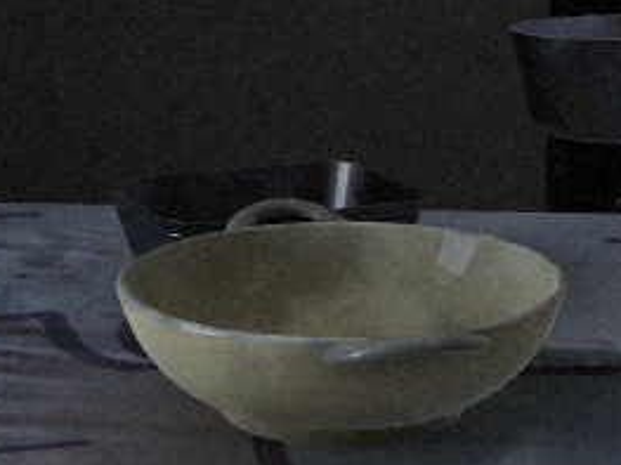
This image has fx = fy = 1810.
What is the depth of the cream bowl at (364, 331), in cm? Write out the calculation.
Real size ≈ 16.1 cm
Edges: (115, 287), (526, 365)
Size in the image = √((526 − 115)² + (365 − 287)²) = 418 px
Depth = focal length × real size ÷ size in the image = 1810 × 16.1 ÷ 418 = 69.7 cm
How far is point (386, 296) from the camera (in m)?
0.783
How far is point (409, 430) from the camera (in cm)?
68.2
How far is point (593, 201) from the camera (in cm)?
161.8
